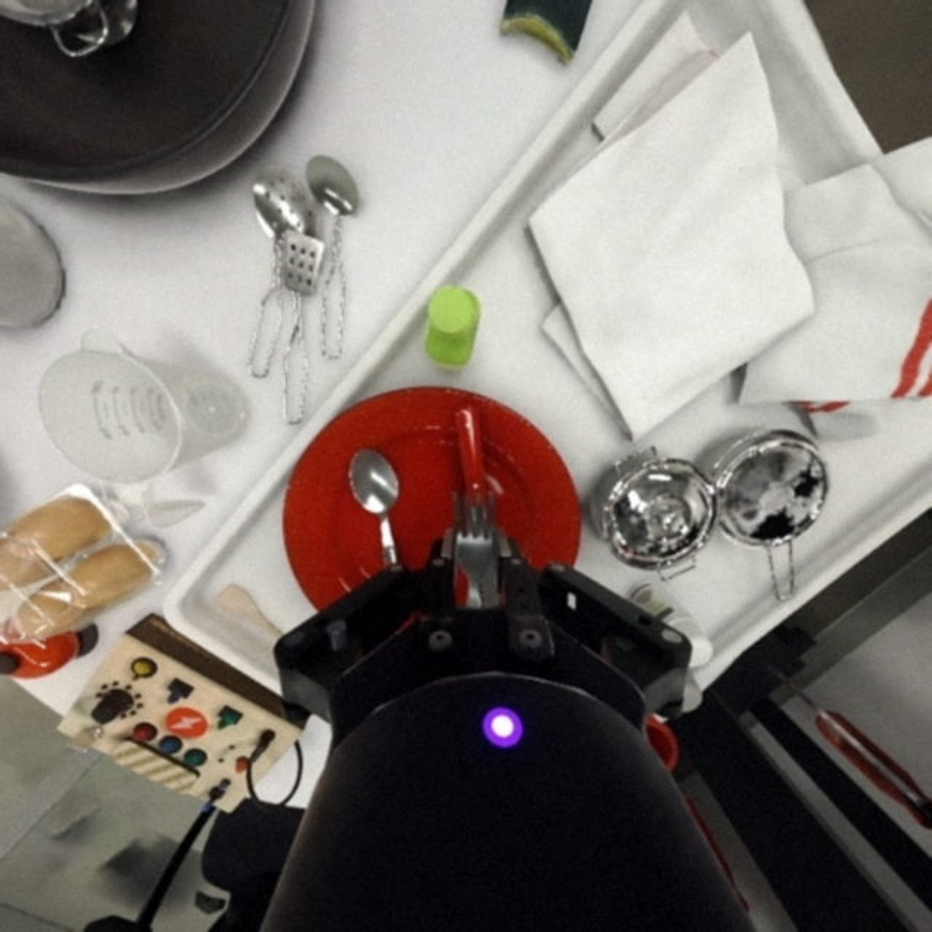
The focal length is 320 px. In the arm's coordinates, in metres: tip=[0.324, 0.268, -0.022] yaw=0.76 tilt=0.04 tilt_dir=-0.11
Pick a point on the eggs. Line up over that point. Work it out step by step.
Eggs: at (57, 561)
Spot straight below the gripper: (470, 499)
Error right in the image ≈ -0.300 m
Error up in the image ≈ -0.033 m
Image right, in the arm's axes = (cos(yaw), sin(yaw)) = (cos(0.76), sin(0.76)) = (0.725, 0.689)
Image up, in the arm's axes = (-sin(yaw), cos(yaw)) = (-0.689, 0.725)
Move = error right · image right + error up · image up = -0.300 · (0.725, 0.689) + (-0.033) · (-0.689, 0.725) = (-0.195, -0.231) m
Target = tip + move = (0.324, 0.268) + (-0.195, -0.231) = (0.129, 0.037) m
Distance to move = √((-0.195)² + (-0.231)²) = 0.302 m
Lined up before moving (within 0.02 m)? 0.302 ≥ 0.02, so no
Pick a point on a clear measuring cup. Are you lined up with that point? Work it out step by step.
Clear measuring cup: at (136, 428)
Spot straight below the gripper: (470, 499)
Error right in the image ≈ -0.254 m
Error up in the image ≈ 0.059 m
Image right, in the arm's axes = (cos(yaw), sin(yaw)) = (cos(0.76), sin(0.76)) = (0.725, 0.689)
Image up, in the arm's axes = (-sin(yaw), cos(yaw)) = (-0.689, 0.725)
Move = error right · image right + error up · image up = -0.254 · (0.725, 0.689) + 0.059 · (-0.689, 0.725) = (-0.225, -0.132) m
Target = tip + move = (0.324, 0.268) + (-0.225, -0.132) = (0.099, 0.136) m
Distance to move = √((-0.225)² + (-0.132)²) = 0.261 m
Lined up (within 0.02 m)? 0.261 ≥ 0.02, so no
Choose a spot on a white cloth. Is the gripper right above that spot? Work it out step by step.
White cloth: at (663, 267)
Spot straight below the gripper: (470, 499)
Error right in the image ≈ 0.130 m
Error up in the image ≈ 0.172 m
Image right, in the arm's axes = (cos(yaw), sin(yaw)) = (cos(0.76), sin(0.76)) = (0.725, 0.689)
Image up, in the arm's axes = (-sin(yaw), cos(yaw)) = (-0.689, 0.725)
Move = error right · image right + error up · image up = 0.130 · (0.725, 0.689) + 0.172 · (-0.689, 0.725) = (-0.024, 0.214) m
Target = tip + move = (0.324, 0.268) + (-0.024, 0.214) = (0.300, 0.482) m
Distance to move = √((-0.024)² + 0.214²) = 0.215 m
Lined up (within 0.02 m)? 0.215 ≥ 0.02, so no
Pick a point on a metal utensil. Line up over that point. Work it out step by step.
Metal utensil: at (274, 169)
Spot straight below the gripper: (470, 499)
Error right in the image ≈ -0.135 m
Error up in the image ≈ 0.235 m
Image right, in the arm's axes = (cos(yaw), sin(yaw)) = (cos(0.76), sin(0.76)) = (0.725, 0.689)
Image up, in the arm's axes = (-sin(yaw), cos(yaw)) = (-0.689, 0.725)
Move = error right · image right + error up · image up = -0.135 · (0.725, 0.689) + 0.235 · (-0.689, 0.725) = (-0.260, 0.077) m
Target = tip + move = (0.324, 0.268) + (-0.260, 0.077) = (0.064, 0.345) m
Distance to move = √((-0.260)² + 0.077²) = 0.271 m
Lined up before moving (within 0.02 m)? 0.271 ≥ 0.02, so no
